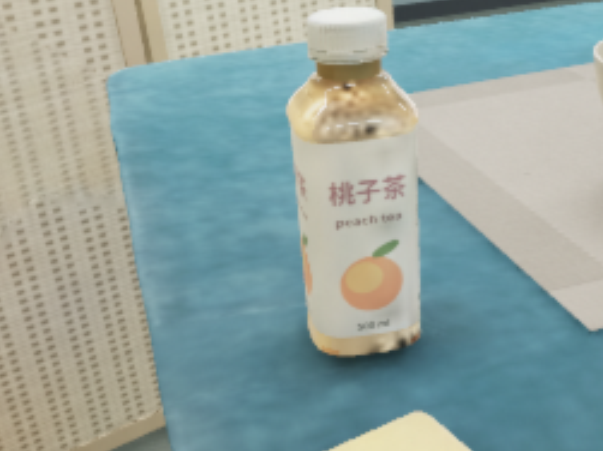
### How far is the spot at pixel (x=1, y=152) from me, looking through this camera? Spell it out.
one thousand two hundred fifty-three millimetres

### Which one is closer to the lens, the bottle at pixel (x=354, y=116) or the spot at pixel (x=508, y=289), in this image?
the bottle at pixel (x=354, y=116)

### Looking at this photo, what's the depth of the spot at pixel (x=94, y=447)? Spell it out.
one thousand four hundred ninety-nine millimetres

